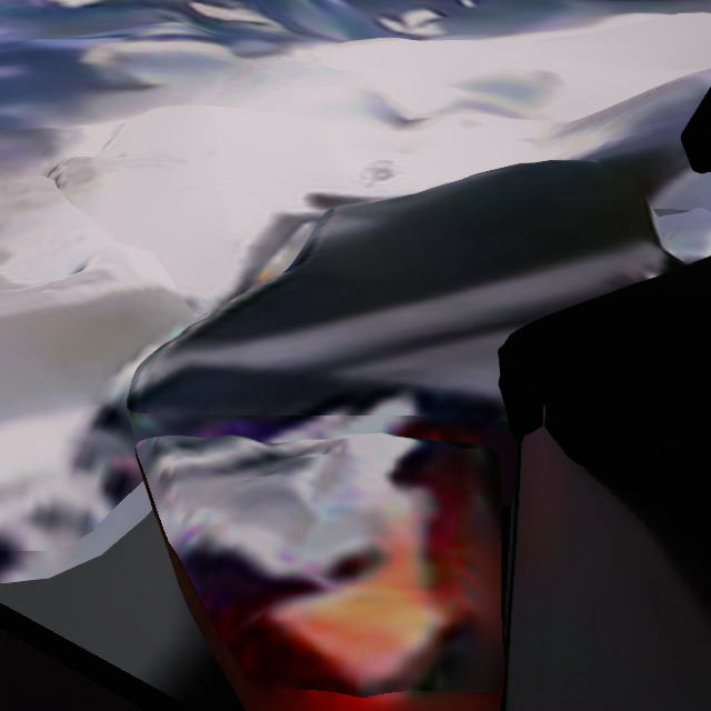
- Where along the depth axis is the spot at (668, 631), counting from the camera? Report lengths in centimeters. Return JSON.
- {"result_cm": 27.6}
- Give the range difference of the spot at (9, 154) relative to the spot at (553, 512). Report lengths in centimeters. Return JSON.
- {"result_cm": 32.9}
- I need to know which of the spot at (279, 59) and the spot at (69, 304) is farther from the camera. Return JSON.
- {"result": "spot at (279, 59)"}
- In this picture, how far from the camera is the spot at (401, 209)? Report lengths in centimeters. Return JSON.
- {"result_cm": 54.9}
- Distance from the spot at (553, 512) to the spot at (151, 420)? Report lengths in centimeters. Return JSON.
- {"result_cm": 21.3}
